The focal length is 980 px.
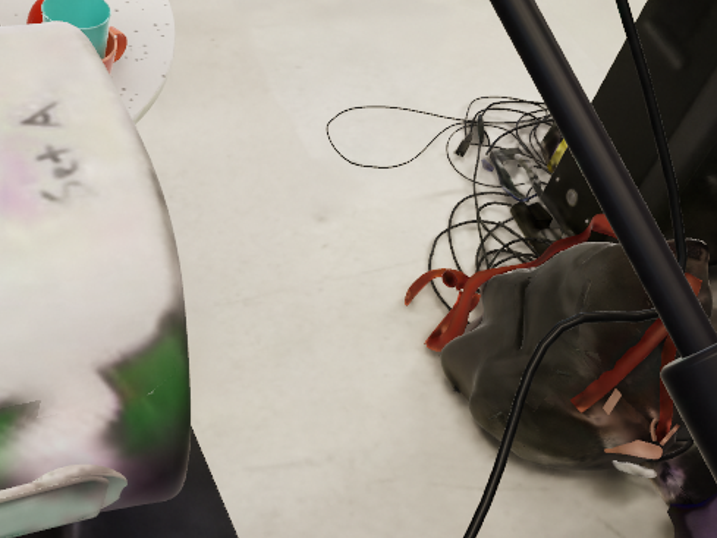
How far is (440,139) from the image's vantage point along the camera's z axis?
1.728 m

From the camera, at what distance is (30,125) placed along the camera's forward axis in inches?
11.63

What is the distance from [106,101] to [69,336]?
8.1 cm

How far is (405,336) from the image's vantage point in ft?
4.621

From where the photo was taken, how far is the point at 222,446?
1222 mm

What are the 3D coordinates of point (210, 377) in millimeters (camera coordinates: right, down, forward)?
(-196, 144, 1288)

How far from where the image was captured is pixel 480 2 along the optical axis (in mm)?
2061

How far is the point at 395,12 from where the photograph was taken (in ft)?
6.458

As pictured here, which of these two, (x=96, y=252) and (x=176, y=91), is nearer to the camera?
(x=96, y=252)

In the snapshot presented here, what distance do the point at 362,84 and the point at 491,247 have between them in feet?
1.383

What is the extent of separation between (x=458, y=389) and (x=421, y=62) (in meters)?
0.766

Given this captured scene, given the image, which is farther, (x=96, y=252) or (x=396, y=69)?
(x=396, y=69)

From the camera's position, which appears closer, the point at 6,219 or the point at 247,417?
the point at 6,219

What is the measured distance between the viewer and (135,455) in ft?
0.903

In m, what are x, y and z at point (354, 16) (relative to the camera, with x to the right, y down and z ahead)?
(-0.009, -0.489, 1.927)

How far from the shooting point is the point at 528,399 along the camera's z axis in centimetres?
116.0

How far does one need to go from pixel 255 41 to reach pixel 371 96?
0.782 ft
